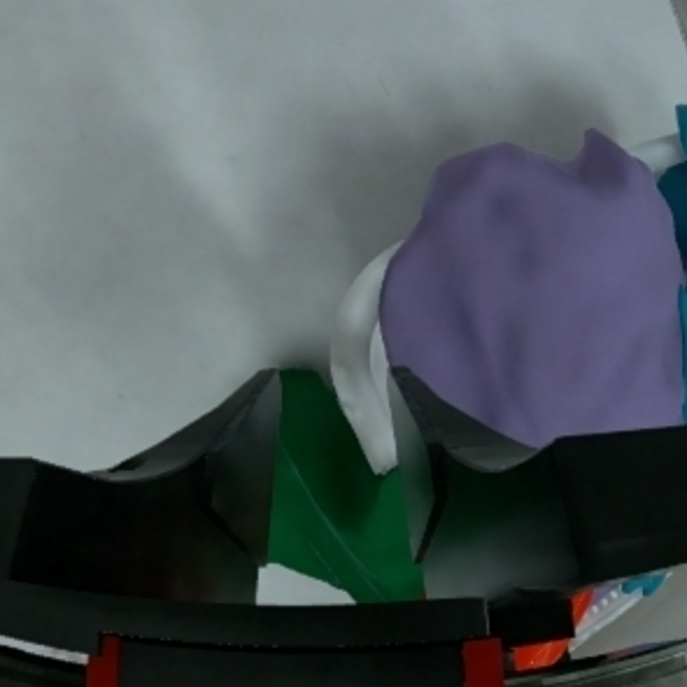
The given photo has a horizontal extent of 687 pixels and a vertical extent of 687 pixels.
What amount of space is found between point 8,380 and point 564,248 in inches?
10.88

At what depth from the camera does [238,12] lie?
197 mm

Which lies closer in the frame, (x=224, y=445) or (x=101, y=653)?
(x=101, y=653)

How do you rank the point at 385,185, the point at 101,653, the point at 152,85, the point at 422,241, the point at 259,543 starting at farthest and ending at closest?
1. the point at 385,185
2. the point at 152,85
3. the point at 422,241
4. the point at 259,543
5. the point at 101,653

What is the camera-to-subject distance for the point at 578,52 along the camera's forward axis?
24.7cm

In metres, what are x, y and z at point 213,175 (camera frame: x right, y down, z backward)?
(-0.064, -0.085, -0.222)

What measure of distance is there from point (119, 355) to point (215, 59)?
0.16 meters

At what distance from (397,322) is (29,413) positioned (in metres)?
0.22

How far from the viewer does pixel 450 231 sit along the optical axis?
14.5cm

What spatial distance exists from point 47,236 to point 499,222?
0.21 m

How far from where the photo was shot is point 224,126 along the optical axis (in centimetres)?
21.5

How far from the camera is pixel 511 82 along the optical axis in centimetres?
24.4

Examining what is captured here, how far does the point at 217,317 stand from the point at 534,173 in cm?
17.1

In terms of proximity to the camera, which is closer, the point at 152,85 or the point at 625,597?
the point at 152,85

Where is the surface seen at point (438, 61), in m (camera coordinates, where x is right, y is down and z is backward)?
(0.052, -0.159, -0.231)

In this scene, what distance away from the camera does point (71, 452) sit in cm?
24.3

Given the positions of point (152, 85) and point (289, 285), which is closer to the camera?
point (152, 85)

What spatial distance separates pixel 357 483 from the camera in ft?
0.66

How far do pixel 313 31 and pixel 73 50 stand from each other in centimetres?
12.1

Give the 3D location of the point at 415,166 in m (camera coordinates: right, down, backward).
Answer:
(0.039, -0.098, -0.248)

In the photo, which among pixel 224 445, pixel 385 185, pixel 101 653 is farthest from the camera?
pixel 385 185

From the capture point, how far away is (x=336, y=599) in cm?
33.8

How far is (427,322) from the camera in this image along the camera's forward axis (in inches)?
6.17
